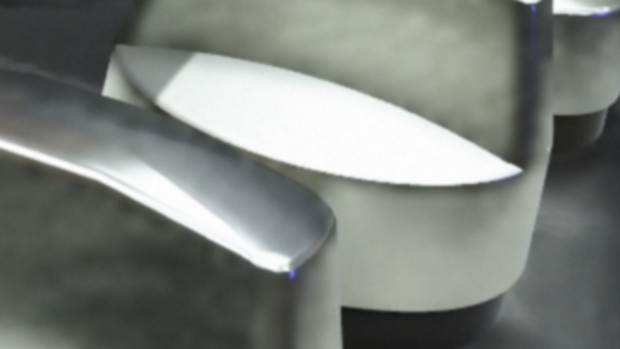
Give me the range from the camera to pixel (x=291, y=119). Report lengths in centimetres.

About 18.7 centimeters

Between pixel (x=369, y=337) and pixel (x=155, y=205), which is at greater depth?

Pixel (x=369, y=337)

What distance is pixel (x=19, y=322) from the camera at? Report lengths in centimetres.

About 12.8 centimeters

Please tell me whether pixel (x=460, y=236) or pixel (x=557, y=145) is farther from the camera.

Pixel (x=557, y=145)

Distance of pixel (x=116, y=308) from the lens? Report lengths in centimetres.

About 12.6 centimeters

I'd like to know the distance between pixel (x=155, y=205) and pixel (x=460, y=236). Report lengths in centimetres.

About 7.0 centimeters

